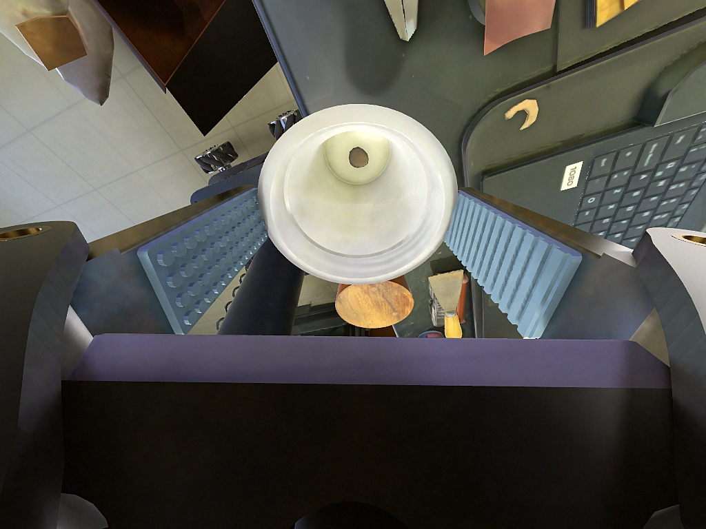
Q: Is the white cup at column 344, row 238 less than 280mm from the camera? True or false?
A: True.
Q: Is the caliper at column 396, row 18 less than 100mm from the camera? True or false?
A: False.
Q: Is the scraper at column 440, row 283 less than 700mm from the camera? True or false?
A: True.
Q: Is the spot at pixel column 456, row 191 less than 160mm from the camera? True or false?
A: True.
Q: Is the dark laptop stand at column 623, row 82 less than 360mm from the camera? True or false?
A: True.
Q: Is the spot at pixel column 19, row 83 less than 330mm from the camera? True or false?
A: False.
